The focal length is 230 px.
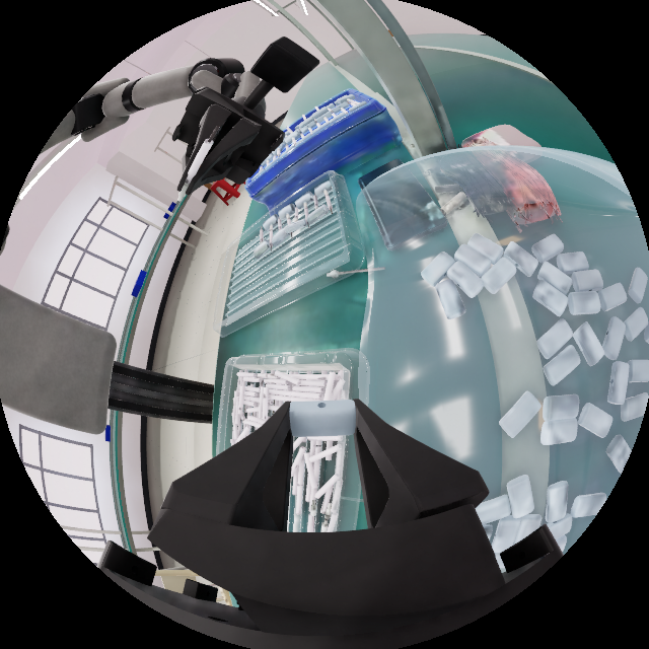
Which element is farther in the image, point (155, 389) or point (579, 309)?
point (155, 389)

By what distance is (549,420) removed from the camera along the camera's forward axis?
0.095 metres

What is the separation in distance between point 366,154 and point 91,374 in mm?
559

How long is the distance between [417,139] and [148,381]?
25.23 inches

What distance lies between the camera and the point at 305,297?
29.0 centimetres

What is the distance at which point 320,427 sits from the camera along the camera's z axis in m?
0.099

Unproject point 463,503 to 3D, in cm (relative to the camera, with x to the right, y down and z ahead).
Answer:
(3.1, 4.0, 3.3)

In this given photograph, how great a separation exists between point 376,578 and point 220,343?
1.370ft

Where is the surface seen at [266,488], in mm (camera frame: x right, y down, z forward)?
(-25, 70, 78)

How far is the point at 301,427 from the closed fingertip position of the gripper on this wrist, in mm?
16

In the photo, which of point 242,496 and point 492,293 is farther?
point 492,293

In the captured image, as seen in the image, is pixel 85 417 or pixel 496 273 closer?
pixel 496 273

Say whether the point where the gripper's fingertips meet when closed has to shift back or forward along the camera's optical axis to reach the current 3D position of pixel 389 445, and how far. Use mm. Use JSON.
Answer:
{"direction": "back", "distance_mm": 52}

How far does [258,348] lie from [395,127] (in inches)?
16.81

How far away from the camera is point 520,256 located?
13.9 centimetres

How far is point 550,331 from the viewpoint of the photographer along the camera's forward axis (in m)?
0.115

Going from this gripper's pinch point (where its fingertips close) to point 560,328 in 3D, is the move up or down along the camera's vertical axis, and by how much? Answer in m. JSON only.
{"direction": "up", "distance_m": 0.041}

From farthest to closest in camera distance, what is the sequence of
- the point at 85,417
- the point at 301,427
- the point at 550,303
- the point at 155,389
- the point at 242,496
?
1. the point at 155,389
2. the point at 85,417
3. the point at 550,303
4. the point at 301,427
5. the point at 242,496

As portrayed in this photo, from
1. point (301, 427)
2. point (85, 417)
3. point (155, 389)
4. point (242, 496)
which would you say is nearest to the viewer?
point (242, 496)

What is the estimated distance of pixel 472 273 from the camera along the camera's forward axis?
16.3 centimetres

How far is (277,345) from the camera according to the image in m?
0.294

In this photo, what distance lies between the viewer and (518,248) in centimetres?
14.1

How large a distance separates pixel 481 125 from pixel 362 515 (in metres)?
0.545

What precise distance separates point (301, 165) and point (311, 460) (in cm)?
42.4

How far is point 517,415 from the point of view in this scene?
111 mm

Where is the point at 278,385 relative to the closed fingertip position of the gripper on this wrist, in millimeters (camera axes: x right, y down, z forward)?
(-52, 27, 142)

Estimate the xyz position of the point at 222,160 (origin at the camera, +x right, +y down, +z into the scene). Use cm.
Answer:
(-9.0, -14.5, 15.3)
